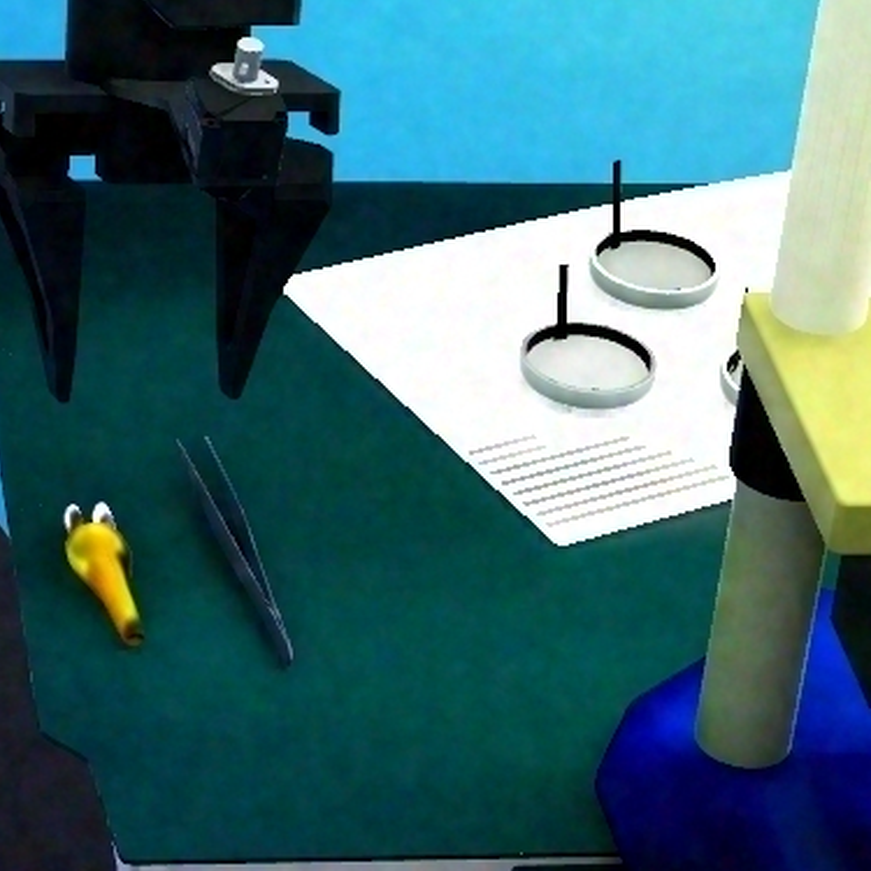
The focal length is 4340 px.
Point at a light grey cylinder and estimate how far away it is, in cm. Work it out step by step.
Location: (758, 651)
Endpoints: (713, 619), (810, 635)
Size in the image = sqrt((810 - 713)**2 + (635 - 619)**2) = 98 px
Real size ~ 2.9 cm
Distance from the camera = focal length * real size / size in the image = 4340 * 2.9 / 98 = 128.4 cm
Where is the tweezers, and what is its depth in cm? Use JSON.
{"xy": [261, 605], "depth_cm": 136.8}
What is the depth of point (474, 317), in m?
1.542
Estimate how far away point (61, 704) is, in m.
1.322
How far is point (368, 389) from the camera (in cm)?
149.7
